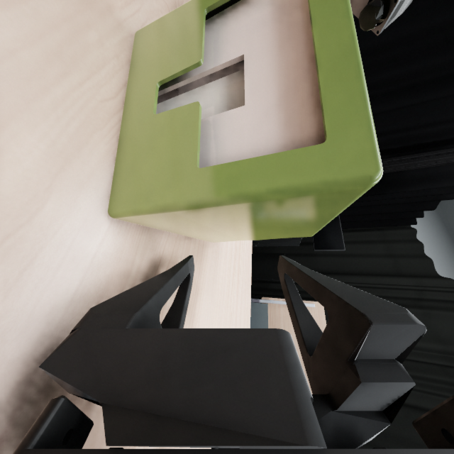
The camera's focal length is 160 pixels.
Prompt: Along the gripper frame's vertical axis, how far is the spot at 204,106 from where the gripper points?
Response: It's 11 centimeters up.

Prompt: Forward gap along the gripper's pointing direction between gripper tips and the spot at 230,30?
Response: 3 centimeters or so.

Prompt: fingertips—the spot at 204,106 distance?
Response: 11 centimeters, roughly.

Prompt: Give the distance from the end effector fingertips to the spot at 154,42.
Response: The gap is 16 centimeters.

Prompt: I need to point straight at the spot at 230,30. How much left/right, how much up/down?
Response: Correction is 1 centimeter left and 15 centimeters up.

